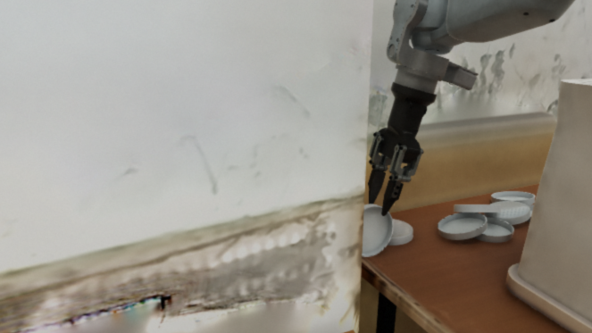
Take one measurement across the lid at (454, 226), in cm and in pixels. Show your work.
True size ~ 9.2 cm
Edges: (437, 226), (487, 226)
Size in the image = 487 - 437 = 50 px
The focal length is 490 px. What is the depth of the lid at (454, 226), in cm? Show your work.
Distance = focal length * true size / size in the image = 490 * 9.2 / 50 = 90.2 cm
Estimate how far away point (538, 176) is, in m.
1.253
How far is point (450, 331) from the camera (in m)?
0.638
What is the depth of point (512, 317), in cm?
67.2
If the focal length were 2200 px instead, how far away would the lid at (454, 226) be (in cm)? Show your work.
Distance = focal length * true size / size in the image = 2200 * 9.2 / 50 = 404.8 cm
